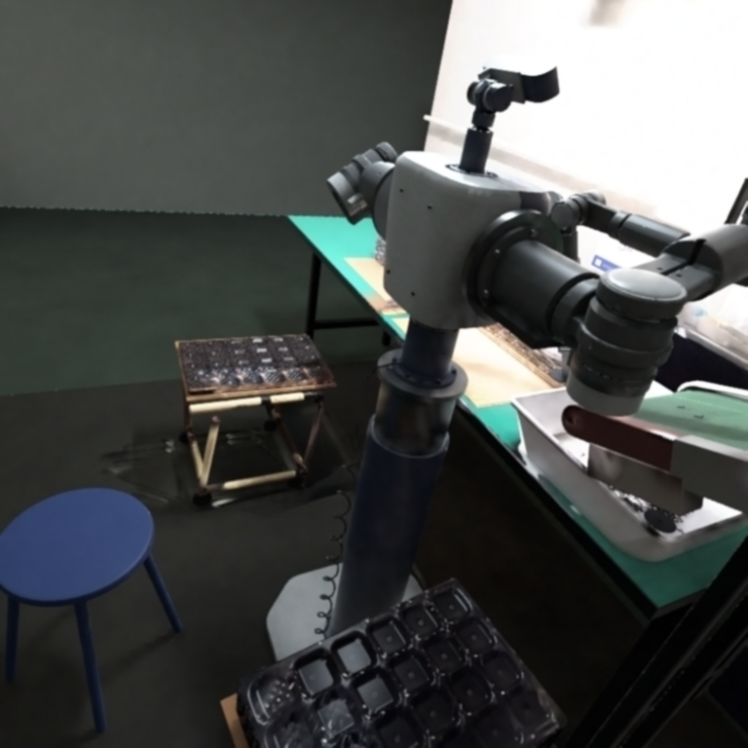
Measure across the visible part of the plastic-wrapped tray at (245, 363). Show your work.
True size: about 48.1 cm
Edge pixels: (183, 369), (321, 357)
Size in pixels = sqrt((321 - 183)^2 + (369 - 357)^2) = 139 px
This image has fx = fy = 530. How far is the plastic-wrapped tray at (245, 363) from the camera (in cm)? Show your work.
Depth = focal length * true size / size in pixels = 530 * 48.1 / 139 = 183.4 cm
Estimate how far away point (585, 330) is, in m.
0.631
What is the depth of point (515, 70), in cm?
78.5
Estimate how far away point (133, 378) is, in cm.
248.5
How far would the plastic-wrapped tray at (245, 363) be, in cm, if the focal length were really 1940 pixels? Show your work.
Depth = focal length * true size / size in pixels = 1940 * 48.1 / 139 = 671.3 cm
